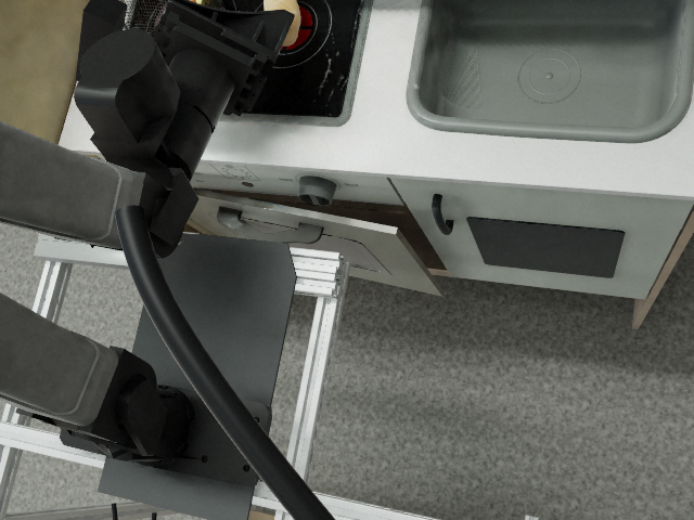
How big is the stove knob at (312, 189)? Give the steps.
True size ~ 3.8 cm
Edge pixels: (298, 187), (334, 193)
Apparent size = sqrt((334 - 298)**2 + (193 - 187)**2) = 36 px
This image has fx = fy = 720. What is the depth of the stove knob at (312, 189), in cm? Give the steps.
Distance = focal length * true size / apparent size = 720 * 3.8 / 36 = 76.0 cm
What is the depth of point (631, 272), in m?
0.868
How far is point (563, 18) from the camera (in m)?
0.720
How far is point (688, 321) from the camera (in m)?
1.191
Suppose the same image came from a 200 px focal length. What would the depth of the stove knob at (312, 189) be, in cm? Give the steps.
Distance = focal length * true size / apparent size = 200 * 3.8 / 36 = 21.1 cm
